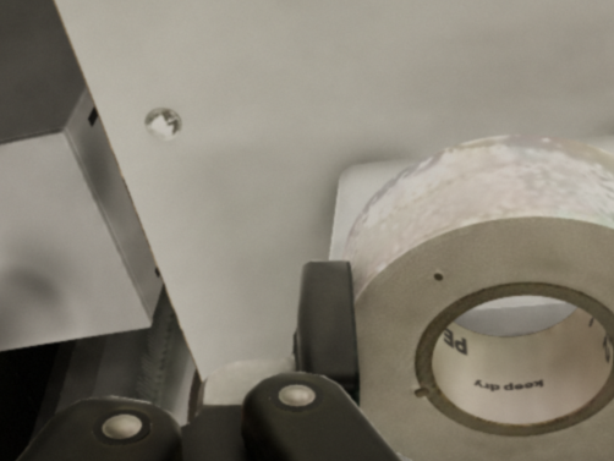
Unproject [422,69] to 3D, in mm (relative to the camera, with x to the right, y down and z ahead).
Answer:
(30, -42, 283)

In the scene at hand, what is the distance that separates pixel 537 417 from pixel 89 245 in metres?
0.770

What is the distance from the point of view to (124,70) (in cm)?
29.2

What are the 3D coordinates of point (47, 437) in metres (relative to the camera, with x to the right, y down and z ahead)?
(-0.026, 0.021, 0.109)

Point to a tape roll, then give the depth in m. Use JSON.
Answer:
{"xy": [411, 272], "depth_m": 0.150}

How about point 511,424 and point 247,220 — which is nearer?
point 511,424

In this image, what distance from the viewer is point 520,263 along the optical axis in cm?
14.8

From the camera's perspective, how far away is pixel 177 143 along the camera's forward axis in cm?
30.5

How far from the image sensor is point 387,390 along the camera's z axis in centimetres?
16.5

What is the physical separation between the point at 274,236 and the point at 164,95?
0.181 feet

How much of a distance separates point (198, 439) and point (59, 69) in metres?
0.868

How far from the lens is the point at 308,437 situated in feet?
0.361

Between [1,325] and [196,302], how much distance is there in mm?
682

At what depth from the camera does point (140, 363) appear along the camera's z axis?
121.0 centimetres

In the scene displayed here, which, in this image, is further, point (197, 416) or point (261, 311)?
point (261, 311)

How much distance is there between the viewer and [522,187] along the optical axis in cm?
14.8

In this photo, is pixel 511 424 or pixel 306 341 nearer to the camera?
pixel 306 341

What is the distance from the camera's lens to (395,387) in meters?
0.164
